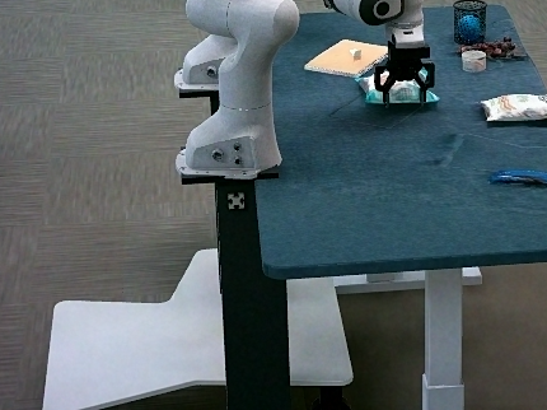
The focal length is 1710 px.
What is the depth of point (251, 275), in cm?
368.7
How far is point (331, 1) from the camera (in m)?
3.856
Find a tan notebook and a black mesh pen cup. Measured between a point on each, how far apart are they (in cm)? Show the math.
Tan notebook: pixel (350, 65), depth ~ 420.5 cm
Black mesh pen cup: pixel (461, 40), depth ~ 439.5 cm
Difference across the image ~ 28.6 cm
Depth difference = 439.5 - 420.5 = 19.0 cm
Distance = sqrt(difference across the image**2 + depth difference**2) = sqrt(28.6**2 + 19.0**2) = 34.3 cm
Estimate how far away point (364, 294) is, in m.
4.690
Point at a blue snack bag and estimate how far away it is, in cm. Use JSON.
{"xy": [506, 178], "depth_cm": 355.7}
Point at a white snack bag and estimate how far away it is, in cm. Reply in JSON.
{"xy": [528, 108], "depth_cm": 386.0}
